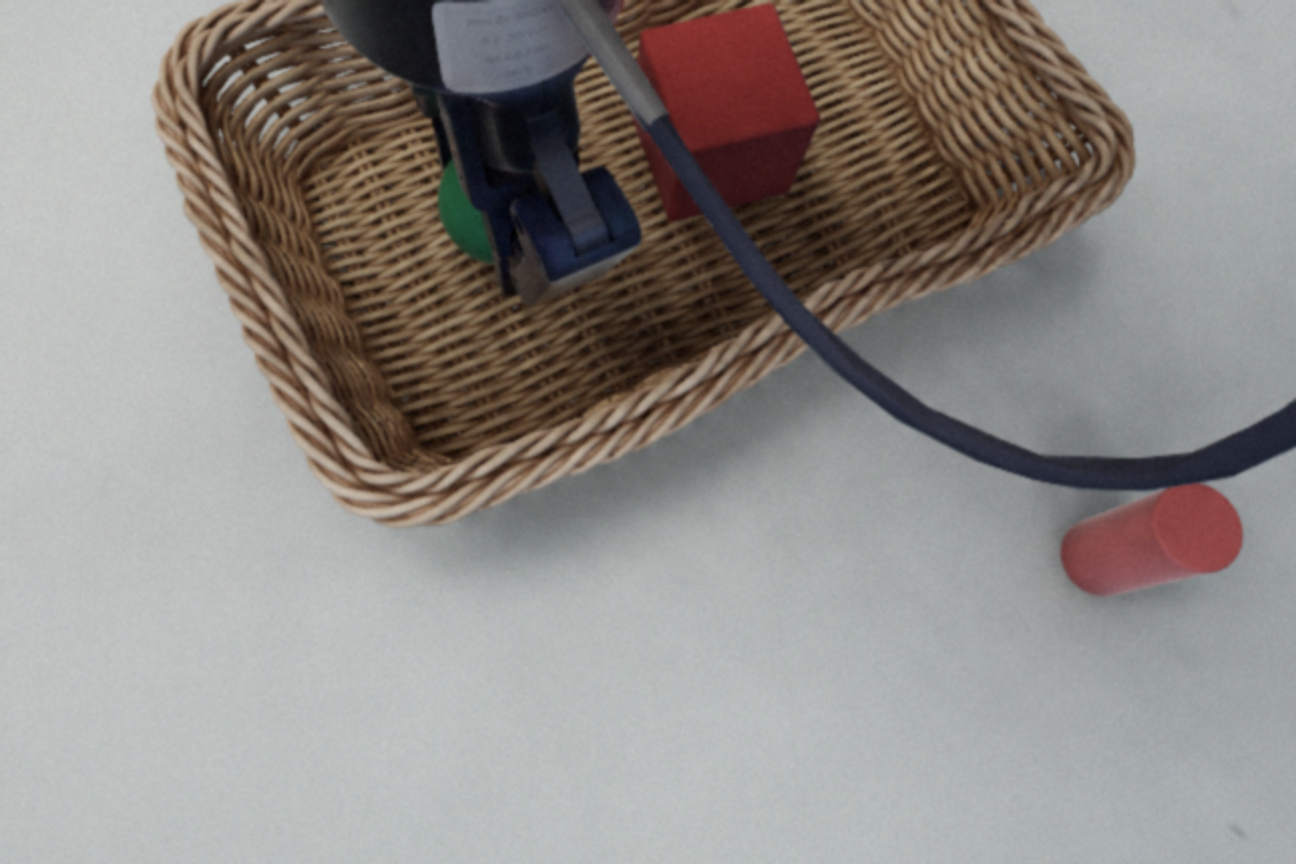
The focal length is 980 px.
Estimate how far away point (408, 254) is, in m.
0.36
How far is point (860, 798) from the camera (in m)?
0.34
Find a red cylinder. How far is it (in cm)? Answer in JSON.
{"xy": [1188, 547], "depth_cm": 30.3}
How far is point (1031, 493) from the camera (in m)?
0.37
